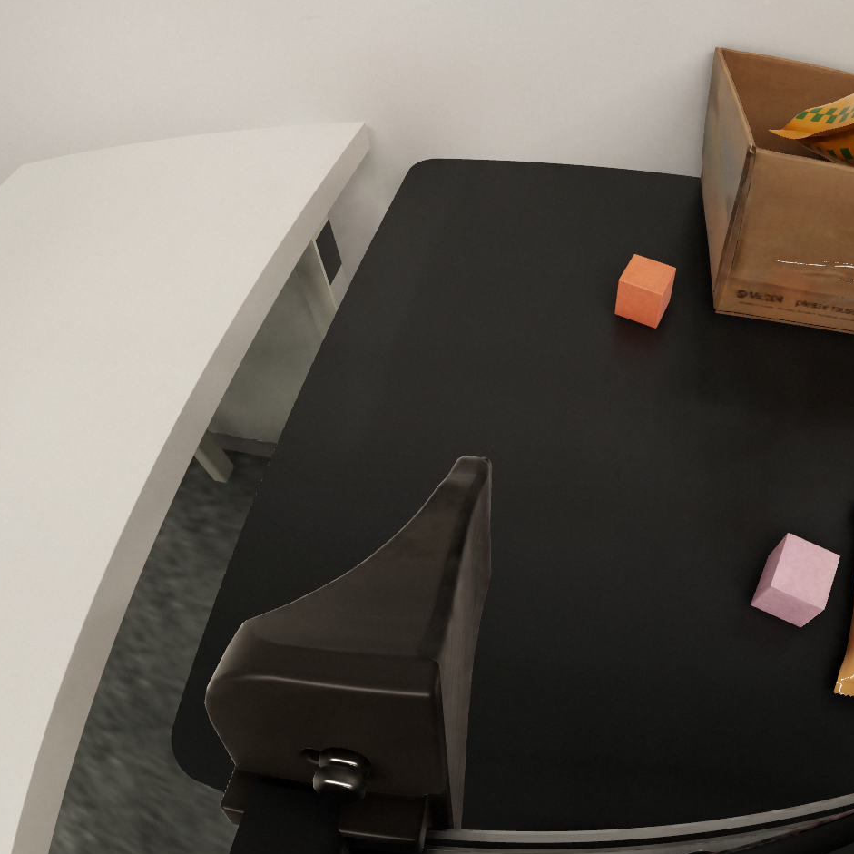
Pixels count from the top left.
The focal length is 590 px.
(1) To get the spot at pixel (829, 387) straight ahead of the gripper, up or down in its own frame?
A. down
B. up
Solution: A
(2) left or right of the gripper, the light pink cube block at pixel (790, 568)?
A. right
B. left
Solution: A
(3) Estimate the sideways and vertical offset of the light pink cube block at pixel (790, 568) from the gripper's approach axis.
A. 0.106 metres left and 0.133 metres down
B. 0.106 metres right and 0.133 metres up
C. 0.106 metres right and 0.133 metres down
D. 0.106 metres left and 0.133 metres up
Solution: C
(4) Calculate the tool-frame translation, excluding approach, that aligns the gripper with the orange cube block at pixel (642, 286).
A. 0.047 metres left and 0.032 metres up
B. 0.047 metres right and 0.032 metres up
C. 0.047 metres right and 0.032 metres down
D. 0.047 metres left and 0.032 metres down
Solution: C
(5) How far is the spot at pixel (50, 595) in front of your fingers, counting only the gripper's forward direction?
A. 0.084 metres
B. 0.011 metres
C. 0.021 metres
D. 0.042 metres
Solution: A
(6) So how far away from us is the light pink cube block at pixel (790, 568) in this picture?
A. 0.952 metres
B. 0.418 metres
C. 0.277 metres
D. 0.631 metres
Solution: C
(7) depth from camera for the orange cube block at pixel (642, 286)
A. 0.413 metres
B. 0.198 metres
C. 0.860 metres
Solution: A
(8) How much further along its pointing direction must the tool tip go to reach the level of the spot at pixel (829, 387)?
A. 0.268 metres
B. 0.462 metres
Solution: A
